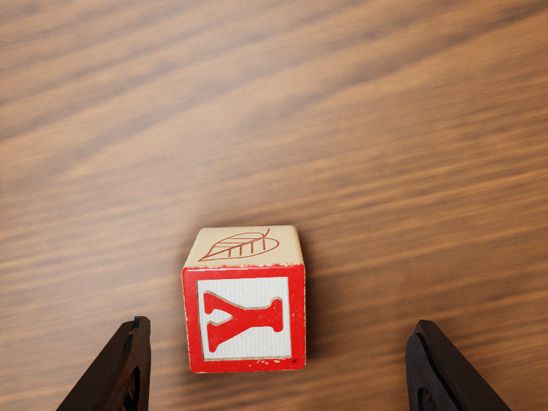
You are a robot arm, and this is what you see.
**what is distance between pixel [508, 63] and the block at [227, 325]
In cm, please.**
10.5 cm

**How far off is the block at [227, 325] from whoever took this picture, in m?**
0.109 m

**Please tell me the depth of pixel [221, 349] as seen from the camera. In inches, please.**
4.4 in

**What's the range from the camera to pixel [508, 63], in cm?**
12.4 cm

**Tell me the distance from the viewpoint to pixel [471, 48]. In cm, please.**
12.2 cm

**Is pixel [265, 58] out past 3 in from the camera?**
yes

